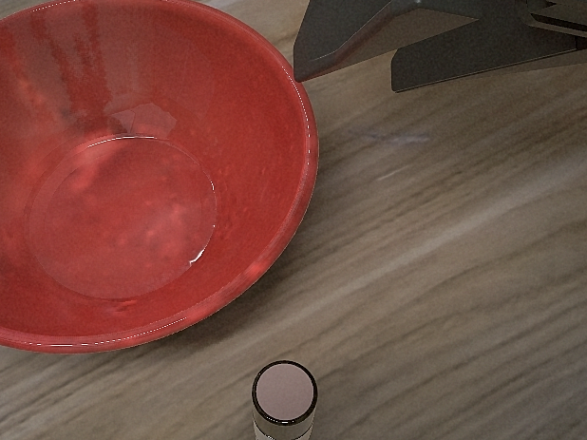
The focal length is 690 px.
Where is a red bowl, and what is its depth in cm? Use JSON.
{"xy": [95, 161], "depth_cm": 31.5}
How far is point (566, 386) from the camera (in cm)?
26.1
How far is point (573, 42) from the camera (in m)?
0.194
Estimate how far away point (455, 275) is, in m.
0.286
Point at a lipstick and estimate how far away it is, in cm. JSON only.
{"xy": [277, 388], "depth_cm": 18.5}
